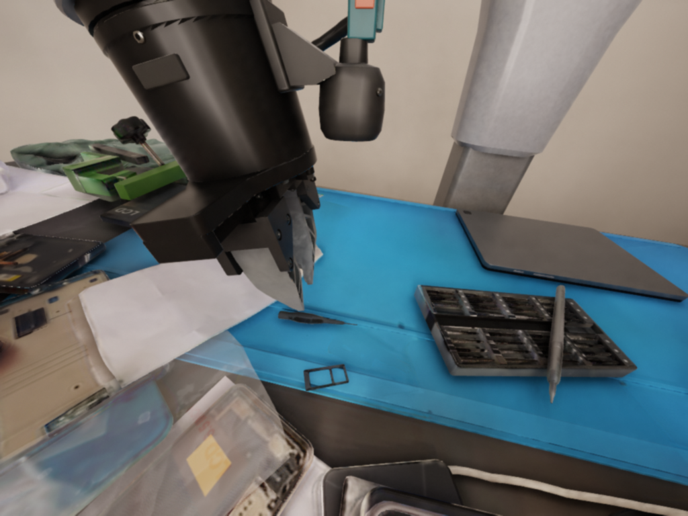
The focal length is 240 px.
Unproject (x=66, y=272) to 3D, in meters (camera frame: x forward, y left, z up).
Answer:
(0.221, 0.256, -0.013)

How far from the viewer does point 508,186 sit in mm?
444

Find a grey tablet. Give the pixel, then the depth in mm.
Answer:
(568, 250), 334 mm

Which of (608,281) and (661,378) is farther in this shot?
(608,281)

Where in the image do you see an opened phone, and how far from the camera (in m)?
(273, 501), 0.118 m

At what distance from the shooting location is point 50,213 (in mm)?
286

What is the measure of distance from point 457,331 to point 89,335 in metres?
0.282

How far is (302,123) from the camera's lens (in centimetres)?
11.5

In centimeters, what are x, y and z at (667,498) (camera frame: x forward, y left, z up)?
(13.8, -18.7, -13.9)

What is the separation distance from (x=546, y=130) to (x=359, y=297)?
1.345 ft

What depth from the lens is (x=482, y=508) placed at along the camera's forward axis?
12.8cm

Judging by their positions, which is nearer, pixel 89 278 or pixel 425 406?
pixel 425 406

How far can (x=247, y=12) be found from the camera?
82 mm

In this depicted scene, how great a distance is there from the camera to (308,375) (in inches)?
6.72

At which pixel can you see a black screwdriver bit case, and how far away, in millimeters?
[520, 321], 215 millimeters

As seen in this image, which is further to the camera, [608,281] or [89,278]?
[608,281]

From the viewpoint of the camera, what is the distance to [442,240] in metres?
0.348

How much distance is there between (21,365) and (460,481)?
282 millimetres

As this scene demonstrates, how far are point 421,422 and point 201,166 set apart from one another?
194 mm

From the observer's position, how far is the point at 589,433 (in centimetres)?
15.9

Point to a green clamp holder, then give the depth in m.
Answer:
(89, 173), 0.312 m
